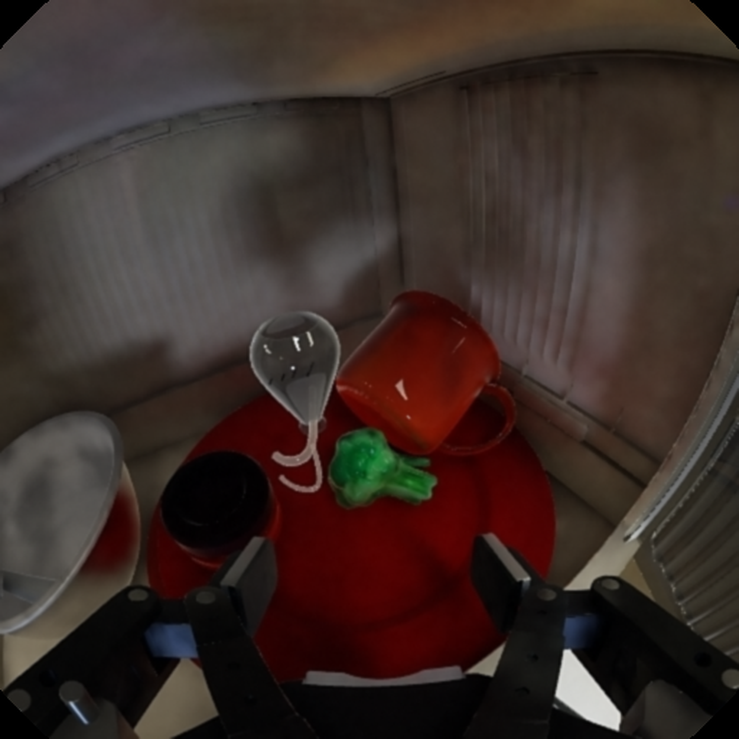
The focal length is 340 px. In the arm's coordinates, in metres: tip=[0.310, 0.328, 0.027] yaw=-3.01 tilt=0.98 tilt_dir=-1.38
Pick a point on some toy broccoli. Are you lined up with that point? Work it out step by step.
Toy broccoli: pixel (361, 481)
Where the gripper would land if lowered straight down: (383, 592)
Error right in the image ≈ -0.008 m
Error up in the image ≈ 0.049 m
Image right, in the arm's axes = (cos(yaw), sin(yaw)) = (cos(-3.01), sin(-3.01)) = (-0.991, -0.131)
Image up, in the arm's axes = (-sin(yaw), cos(yaw)) = (0.131, -0.991)
Move = error right · image right + error up · image up = -0.008 · (-0.991, -0.131) + 0.049 · (0.131, -0.991) = (0.014, -0.048) m
Target = tip + move = (0.310, 0.328) + (0.014, -0.048) = (0.324, 0.280) m
Length of the move = √(0.014² + (-0.048)²) = 0.050 m
Lined up (within 0.02 m)? 0.050 ≥ 0.02, so no
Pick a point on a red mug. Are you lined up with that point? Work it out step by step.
Red mug: pixel (417, 375)
Where the gripper would land if lowered straight down: (383, 592)
Error right in the image ≈ 0.026 m
Error up in the image ≈ 0.083 m
Image right, in the arm's axes = (cos(yaw), sin(yaw)) = (cos(-3.01), sin(-3.01)) = (-0.991, -0.131)
Image up, in the arm's axes = (-sin(yaw), cos(yaw)) = (0.131, -0.991)
Move = error right · image right + error up · image up = 0.026 · (-0.991, -0.131) + 0.083 · (0.131, -0.991) = (-0.015, -0.086) m
Target = tip + move = (0.310, 0.328) + (-0.015, -0.086) = (0.295, 0.242) m
Length of the move = √((-0.015)² + (-0.086)²) = 0.087 m
Lined up (within 0.02 m)? 0.087 ≥ 0.02, so no
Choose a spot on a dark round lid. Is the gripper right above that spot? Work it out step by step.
Dark round lid: pixel (212, 490)
Where the gripper would land if lowered straight down: (383, 592)
Error right in the image ≈ -0.090 m
Error up in the image ≈ 0.041 m
Image right, in the arm's axes = (cos(yaw), sin(yaw)) = (cos(-3.01), sin(-3.01)) = (-0.991, -0.131)
Image up, in the arm's axes = (-sin(yaw), cos(yaw)) = (0.131, -0.991)
Move = error right · image right + error up · image up = -0.090 · (-0.991, -0.131) + 0.041 · (0.131, -0.991) = (0.095, -0.029) m
Target = tip + move = (0.310, 0.328) + (0.095, -0.029) = (0.405, 0.299) m
Length of the move = √(0.095² + (-0.029)²) = 0.099 m
Lined up (within 0.02 m)? 0.099 ≥ 0.02, so no
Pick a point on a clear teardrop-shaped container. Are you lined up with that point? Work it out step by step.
Clear teardrop-shaped container: pixel (287, 352)
Where the gripper would land if lowered straight down: (383, 592)
Error right in the image ≈ -0.048 m
Error up in the image ≈ 0.110 m
Image right, in the arm's axes = (cos(yaw), sin(yaw)) = (cos(-3.01), sin(-3.01)) = (-0.991, -0.131)
Image up, in the arm's axes = (-sin(yaw), cos(yaw)) = (0.131, -0.991)
Move = error right · image right + error up · image up = -0.048 · (-0.991, -0.131) + 0.110 · (0.131, -0.991) = (0.062, -0.103) m
Target = tip + move = (0.310, 0.328) + (0.062, -0.103) = (0.372, 0.225) m
Length of the move = √(0.062² + (-0.103)²) = 0.120 m
Lined up (within 0.02 m)? 0.120 ≥ 0.02, so no
